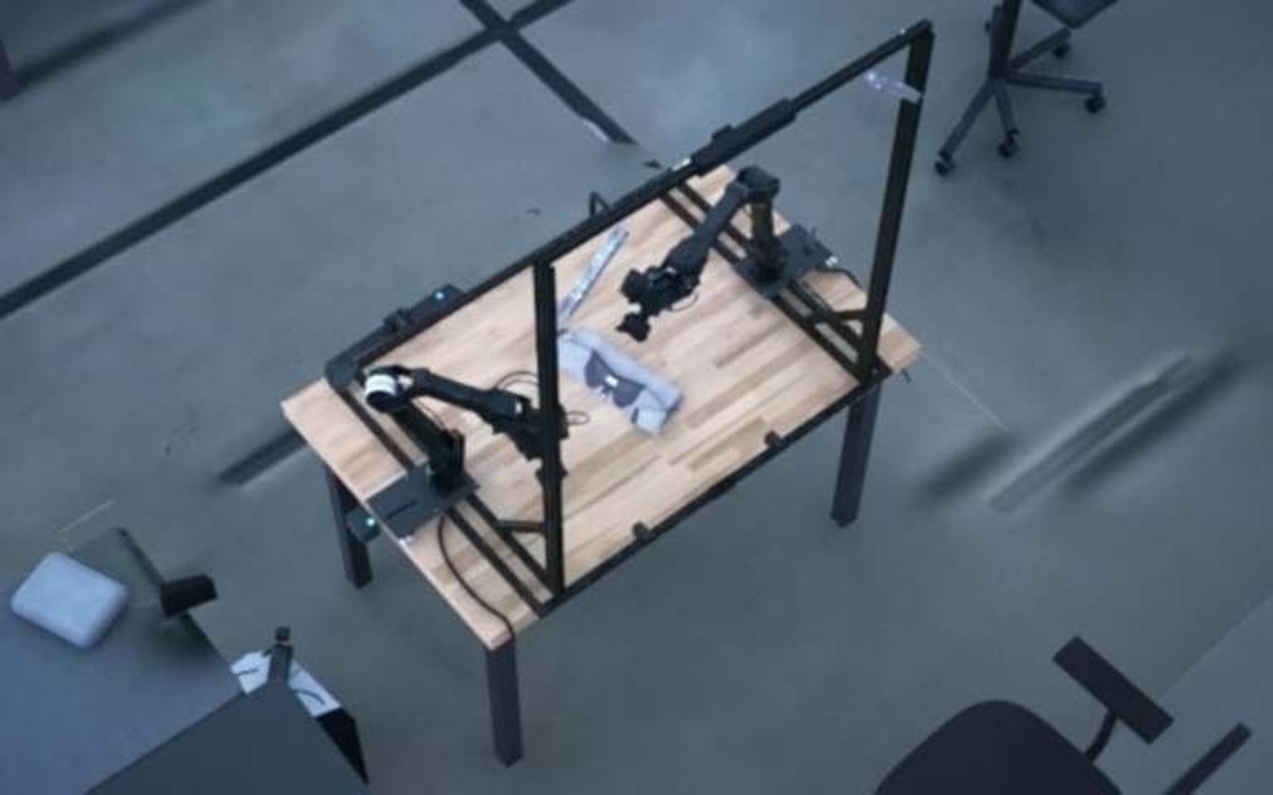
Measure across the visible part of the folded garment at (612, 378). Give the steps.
Actual size ≈ 10.7 cm
Edge pixels: (601, 395), (628, 356)
Apparent size = √((628 - 601)² + (395 - 356)²) = 47 px
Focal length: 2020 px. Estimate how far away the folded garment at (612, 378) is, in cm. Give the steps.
Depth = focal length · actual size / apparent size = 2020 · 10.7 / 47 = 459.9 cm
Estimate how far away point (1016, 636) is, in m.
4.988
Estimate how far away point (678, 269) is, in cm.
423.7
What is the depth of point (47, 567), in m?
4.169
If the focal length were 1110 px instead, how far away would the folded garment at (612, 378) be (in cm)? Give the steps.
Depth = focal length · actual size / apparent size = 1110 · 10.7 / 47 = 252.7 cm
